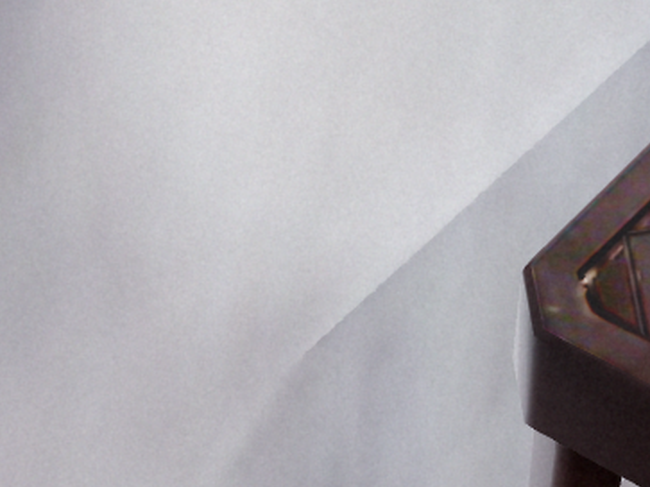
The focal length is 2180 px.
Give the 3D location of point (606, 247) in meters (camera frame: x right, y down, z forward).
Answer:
(0.120, 0.002, 0.946)

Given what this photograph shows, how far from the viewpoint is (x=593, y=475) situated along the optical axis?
0.957 m

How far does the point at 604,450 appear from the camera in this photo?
919 millimetres

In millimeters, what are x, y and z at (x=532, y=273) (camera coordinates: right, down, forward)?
(87, 12, 933)

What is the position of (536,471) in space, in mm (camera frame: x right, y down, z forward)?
(95, 103, 1006)

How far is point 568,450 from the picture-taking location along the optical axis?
3.106ft

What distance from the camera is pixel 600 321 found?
91.2 centimetres

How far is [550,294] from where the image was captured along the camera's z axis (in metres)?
0.923

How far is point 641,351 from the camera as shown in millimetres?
898

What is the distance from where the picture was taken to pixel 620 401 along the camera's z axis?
0.897 m

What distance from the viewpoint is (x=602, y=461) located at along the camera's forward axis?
92.4 centimetres

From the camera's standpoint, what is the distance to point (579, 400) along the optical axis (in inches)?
35.93
